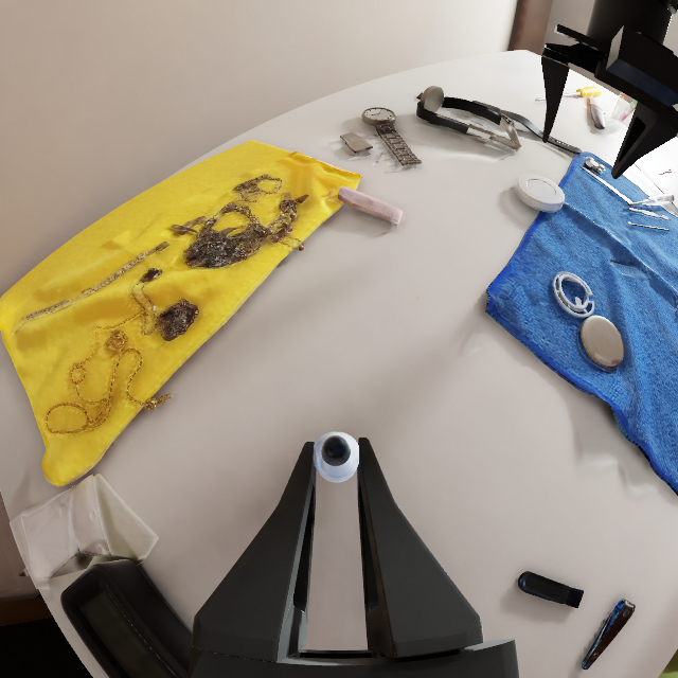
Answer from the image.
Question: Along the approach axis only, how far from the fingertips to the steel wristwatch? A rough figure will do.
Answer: About 0.30 m, forward only.

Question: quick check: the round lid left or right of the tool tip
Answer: I'm going with right.

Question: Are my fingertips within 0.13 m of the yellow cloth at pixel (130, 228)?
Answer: No

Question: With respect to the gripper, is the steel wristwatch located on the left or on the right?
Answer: That's right.

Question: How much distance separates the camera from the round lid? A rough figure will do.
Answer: The depth is 0.24 m.

